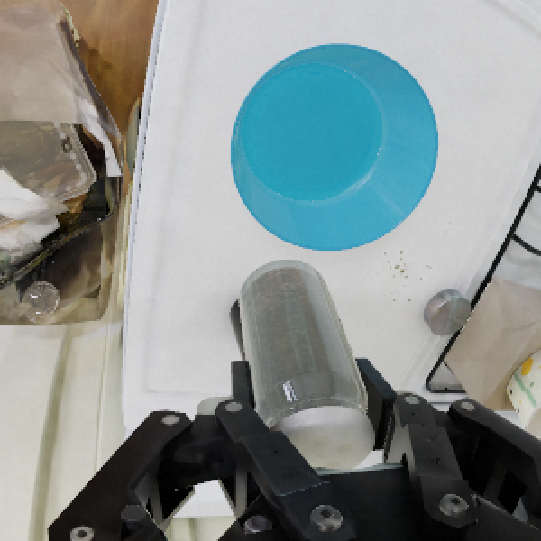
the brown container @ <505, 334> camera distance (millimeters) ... 354
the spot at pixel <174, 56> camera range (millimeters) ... 220
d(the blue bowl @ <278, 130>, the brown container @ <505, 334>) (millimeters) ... 273
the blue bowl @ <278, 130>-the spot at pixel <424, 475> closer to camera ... spot at pixel <424, 475>
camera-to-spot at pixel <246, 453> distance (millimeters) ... 91
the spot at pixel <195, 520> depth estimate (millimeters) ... 387
